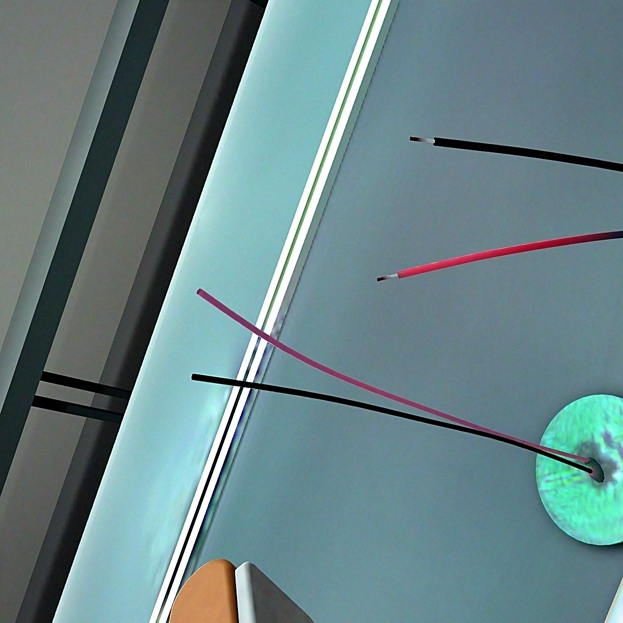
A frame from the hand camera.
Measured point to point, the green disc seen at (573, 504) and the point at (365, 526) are 150 mm apart.
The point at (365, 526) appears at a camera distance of 385 mm.
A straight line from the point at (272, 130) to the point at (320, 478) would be 421 mm long.
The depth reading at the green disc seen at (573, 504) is 264 mm.
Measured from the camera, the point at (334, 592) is 393 mm away.
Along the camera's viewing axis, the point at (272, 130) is 716 mm out.
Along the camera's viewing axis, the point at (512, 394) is 316 mm out.
